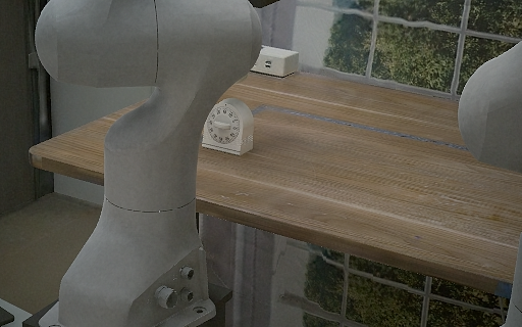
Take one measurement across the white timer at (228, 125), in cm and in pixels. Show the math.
Physical span ≈ 9.7 cm
Edges: (226, 153), (232, 98)
Span in the image = √((232 - 226)² + (153 - 98)²) = 55 px
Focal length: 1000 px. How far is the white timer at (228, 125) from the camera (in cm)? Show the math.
Distance = focal length · physical span / span in the image = 1000 · 9.7 / 55 = 176.4 cm
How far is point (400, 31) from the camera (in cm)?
212.9
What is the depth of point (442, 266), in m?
1.382
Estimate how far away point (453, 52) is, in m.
2.074
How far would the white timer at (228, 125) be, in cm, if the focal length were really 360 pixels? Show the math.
Distance = focal length · physical span / span in the image = 360 · 9.7 / 55 = 63.5 cm
